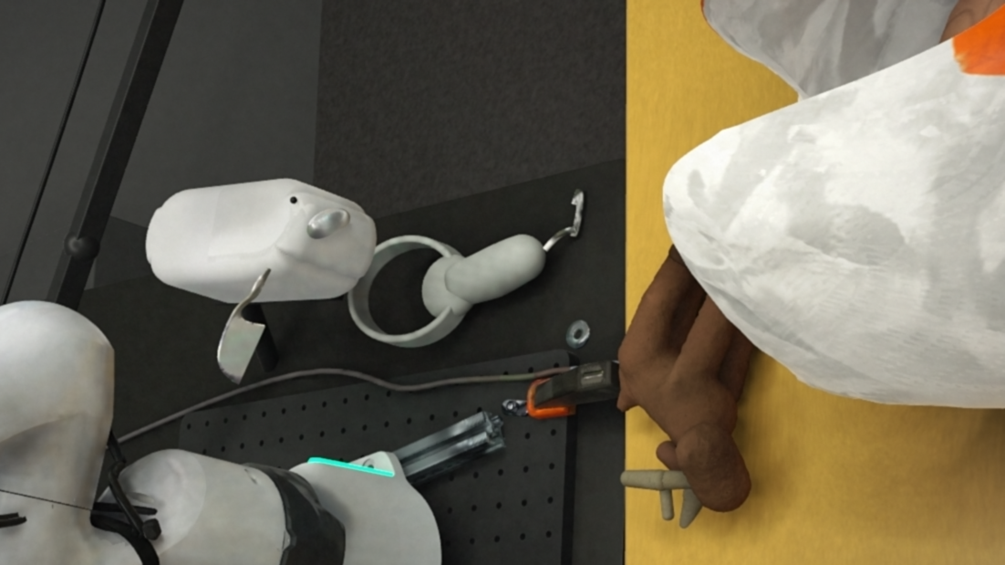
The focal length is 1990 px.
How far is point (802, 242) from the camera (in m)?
1.037
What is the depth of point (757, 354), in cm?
130.9
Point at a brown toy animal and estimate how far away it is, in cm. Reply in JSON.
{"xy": [701, 455], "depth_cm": 123.9}
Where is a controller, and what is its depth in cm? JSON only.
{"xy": [458, 290], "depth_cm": 155.6}
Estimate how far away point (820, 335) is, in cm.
107.3
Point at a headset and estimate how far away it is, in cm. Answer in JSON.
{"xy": [199, 246], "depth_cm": 149.8}
